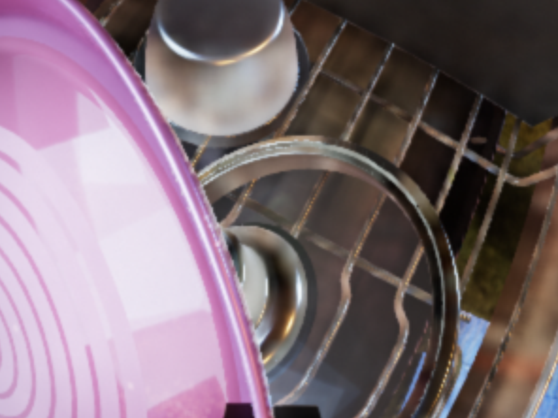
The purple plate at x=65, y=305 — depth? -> 8.6 cm.
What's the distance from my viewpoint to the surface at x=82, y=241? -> 8.3 cm.
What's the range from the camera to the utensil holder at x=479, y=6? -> 18.1 cm.
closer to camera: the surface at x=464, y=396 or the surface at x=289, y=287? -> The surface at x=289, y=287.
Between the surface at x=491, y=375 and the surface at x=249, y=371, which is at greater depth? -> The surface at x=491, y=375.
